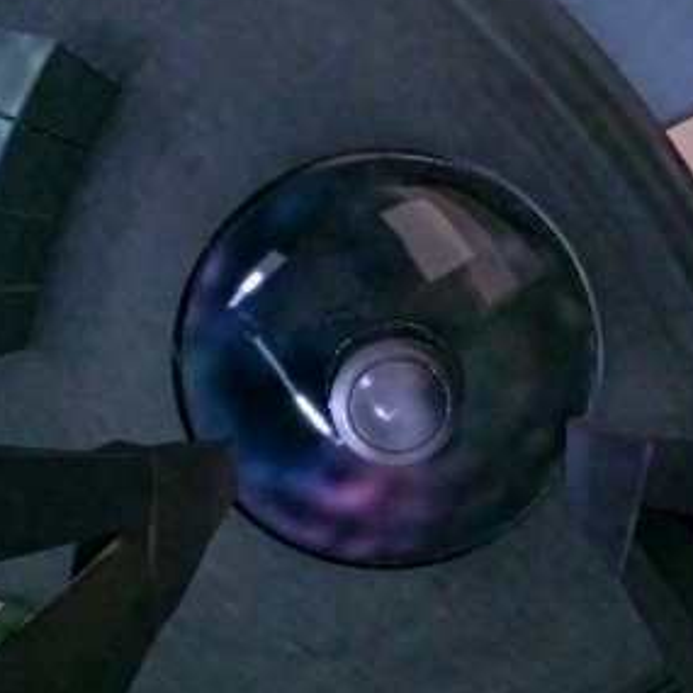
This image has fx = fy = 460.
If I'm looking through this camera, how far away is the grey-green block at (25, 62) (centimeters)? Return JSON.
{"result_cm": 7.8}
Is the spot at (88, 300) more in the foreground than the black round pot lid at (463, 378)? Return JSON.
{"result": false}
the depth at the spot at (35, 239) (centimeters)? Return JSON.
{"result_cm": 11.1}
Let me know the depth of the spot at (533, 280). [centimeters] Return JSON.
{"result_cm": 10.2}
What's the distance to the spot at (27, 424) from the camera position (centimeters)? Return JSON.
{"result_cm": 13.3}
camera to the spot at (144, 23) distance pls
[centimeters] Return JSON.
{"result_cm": 11.1}
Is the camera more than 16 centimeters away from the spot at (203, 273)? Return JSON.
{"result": false}
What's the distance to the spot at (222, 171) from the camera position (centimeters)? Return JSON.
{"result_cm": 11.7}
